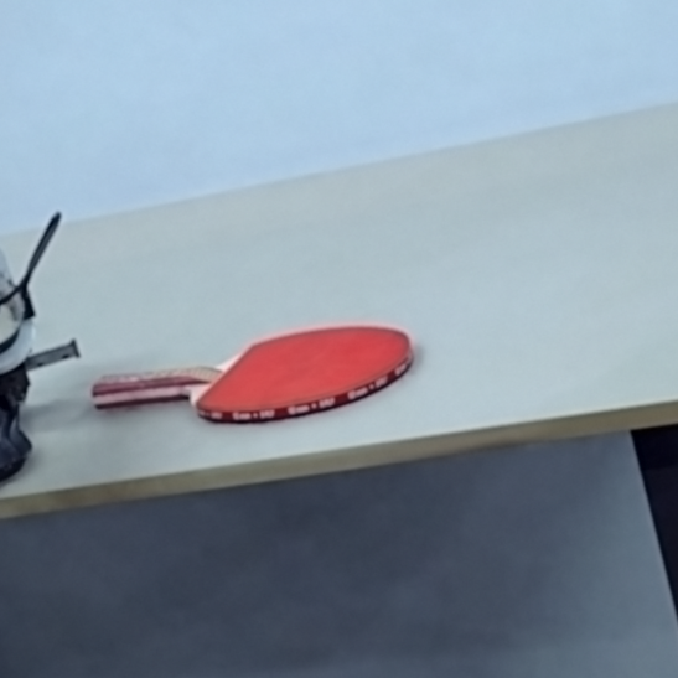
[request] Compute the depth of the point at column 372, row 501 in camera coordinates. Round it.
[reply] 2.3 meters
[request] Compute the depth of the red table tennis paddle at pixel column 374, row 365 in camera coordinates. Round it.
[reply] 1.5 meters
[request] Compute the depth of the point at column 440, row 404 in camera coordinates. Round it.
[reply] 1.4 meters
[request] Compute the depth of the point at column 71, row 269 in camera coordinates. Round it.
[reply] 2.1 meters
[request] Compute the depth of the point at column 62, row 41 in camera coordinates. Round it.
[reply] 2.2 meters
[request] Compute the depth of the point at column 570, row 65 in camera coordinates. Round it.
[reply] 2.1 meters
